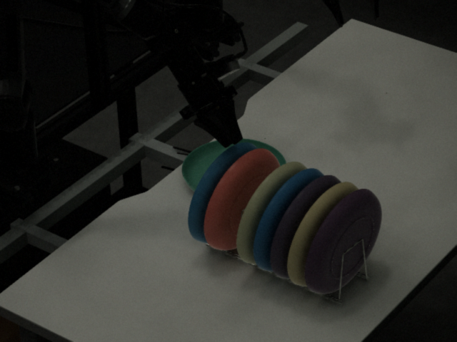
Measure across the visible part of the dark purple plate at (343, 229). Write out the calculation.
Physical size ~ 19.4 cm
Opposite edges: (314, 292), (373, 193)
Size in the image = sqrt((373 - 314)**2 + (292 - 193)**2) = 115 px
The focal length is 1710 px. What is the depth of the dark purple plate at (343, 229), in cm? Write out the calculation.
Depth = focal length * physical size / size in the image = 1710 * 19.4 / 115 = 288.5 cm
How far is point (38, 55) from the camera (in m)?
3.475
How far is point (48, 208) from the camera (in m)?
3.226
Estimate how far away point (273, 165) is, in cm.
300.4
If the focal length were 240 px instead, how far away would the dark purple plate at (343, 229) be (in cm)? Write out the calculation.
Depth = focal length * physical size / size in the image = 240 * 19.4 / 115 = 40.5 cm
